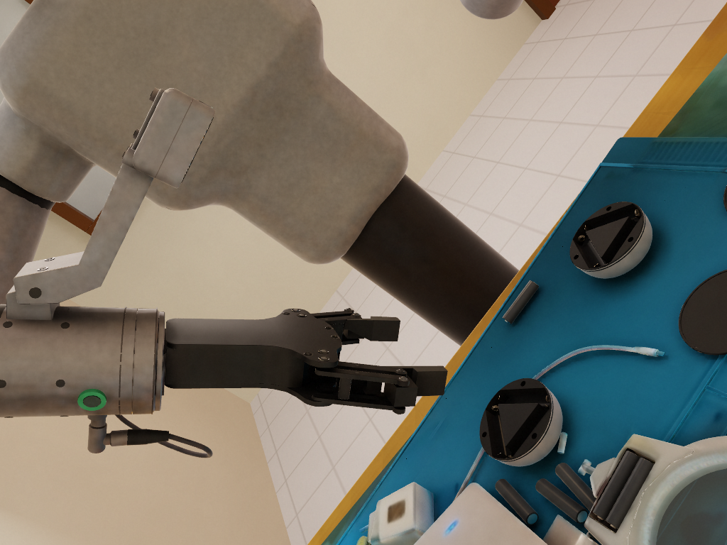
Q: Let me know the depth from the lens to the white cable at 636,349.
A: 44.7 cm
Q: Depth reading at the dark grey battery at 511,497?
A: 45.0 cm
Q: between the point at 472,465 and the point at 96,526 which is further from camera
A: the point at 96,526
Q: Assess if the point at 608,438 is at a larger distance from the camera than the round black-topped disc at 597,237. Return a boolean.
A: false
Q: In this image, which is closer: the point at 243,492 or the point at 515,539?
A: the point at 515,539
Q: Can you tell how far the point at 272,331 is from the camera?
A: 36.7 cm
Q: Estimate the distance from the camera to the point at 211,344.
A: 33.5 cm
